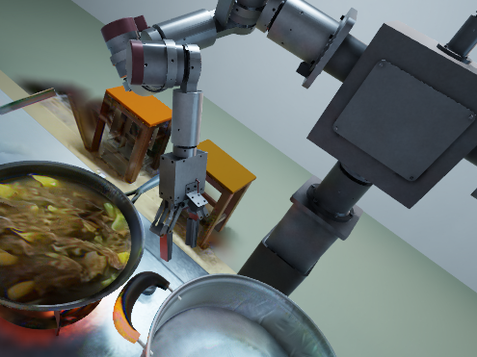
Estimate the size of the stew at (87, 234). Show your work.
Actual size ≈ 6.7 cm
Edge pixels: (69, 223), (101, 242)
Size in the image = √((101 − 69)² + (242 − 223)²) = 37 px
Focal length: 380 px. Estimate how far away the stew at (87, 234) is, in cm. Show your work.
Depth = focal length × actual size ÷ size in the image = 380 × 6.7 ÷ 37 = 68.8 cm
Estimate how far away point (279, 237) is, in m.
1.051
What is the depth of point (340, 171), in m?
0.912
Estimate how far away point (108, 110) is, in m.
2.124
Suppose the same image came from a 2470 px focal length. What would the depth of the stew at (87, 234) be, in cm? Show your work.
Depth = focal length × actual size ÷ size in the image = 2470 × 6.7 ÷ 37 = 447.3 cm
